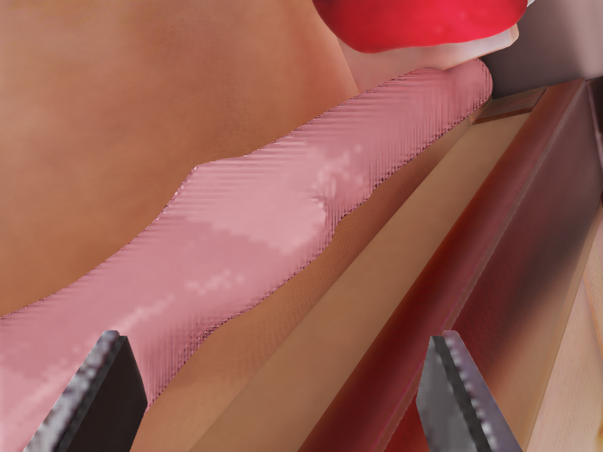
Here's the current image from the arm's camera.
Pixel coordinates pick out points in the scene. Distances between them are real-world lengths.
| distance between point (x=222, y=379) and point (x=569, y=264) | 59.0 cm |
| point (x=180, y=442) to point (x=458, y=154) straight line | 63.3 cm |
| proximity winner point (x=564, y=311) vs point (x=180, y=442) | point (x=180, y=442) |
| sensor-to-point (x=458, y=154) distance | 71.7 cm |
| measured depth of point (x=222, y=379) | 41.6 cm |
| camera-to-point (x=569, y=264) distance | 64.6 cm |
